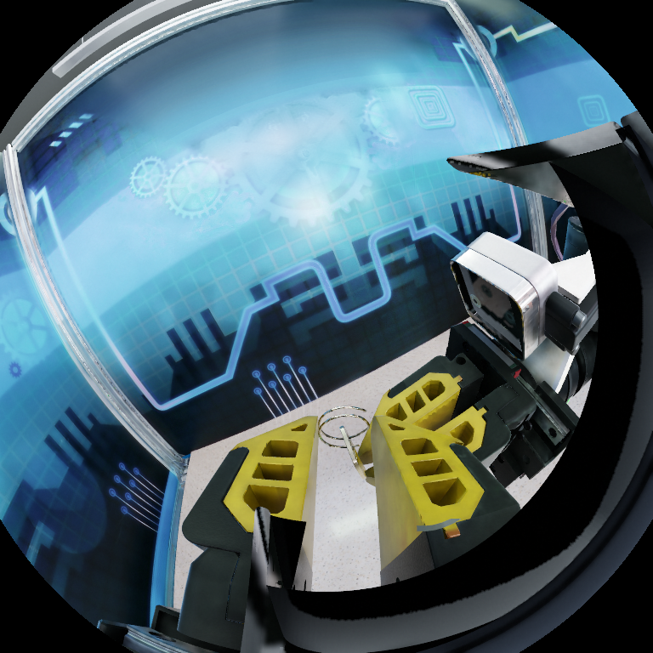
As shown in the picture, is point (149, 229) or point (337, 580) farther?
point (149, 229)

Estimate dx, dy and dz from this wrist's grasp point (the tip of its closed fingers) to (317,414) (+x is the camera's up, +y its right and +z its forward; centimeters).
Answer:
(-14.7, -2.7, 43.3)

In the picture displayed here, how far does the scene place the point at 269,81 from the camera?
33.5 cm

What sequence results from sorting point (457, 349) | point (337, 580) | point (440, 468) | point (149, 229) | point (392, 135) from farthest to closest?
point (392, 135) → point (149, 229) → point (337, 580) → point (457, 349) → point (440, 468)

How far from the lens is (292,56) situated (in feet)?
1.044

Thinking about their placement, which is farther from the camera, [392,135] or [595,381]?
[392,135]

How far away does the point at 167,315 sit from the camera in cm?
44.6

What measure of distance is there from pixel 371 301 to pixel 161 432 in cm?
59.4

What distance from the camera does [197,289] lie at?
0.446 metres

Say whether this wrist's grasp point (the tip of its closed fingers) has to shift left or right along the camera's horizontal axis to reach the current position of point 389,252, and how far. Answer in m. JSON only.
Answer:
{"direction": "right", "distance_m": 0.123}

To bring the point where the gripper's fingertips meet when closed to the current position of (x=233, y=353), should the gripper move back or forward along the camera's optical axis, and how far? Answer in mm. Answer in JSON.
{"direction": "forward", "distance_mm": 399}

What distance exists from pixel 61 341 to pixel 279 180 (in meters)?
0.566

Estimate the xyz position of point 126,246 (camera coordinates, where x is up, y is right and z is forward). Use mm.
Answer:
(153, -381, 379)

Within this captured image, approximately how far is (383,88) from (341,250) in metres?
0.385

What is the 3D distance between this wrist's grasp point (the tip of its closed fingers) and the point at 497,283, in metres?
0.082

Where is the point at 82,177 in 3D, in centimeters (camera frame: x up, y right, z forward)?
(29.9, -48.9, 29.6)

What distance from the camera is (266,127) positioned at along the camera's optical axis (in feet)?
1.223

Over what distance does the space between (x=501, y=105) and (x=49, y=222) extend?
1133 mm

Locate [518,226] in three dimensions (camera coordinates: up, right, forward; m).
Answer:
(0.284, 0.544, 0.564)

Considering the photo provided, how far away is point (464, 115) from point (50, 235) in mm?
990

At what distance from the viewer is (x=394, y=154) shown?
1.444 feet

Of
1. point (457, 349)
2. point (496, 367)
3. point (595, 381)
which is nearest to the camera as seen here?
point (595, 381)

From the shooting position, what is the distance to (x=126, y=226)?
366 mm

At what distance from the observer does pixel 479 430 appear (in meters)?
0.096

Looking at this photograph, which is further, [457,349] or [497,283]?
[457,349]

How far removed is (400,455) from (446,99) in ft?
2.362

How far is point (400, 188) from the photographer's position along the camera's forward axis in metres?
0.469
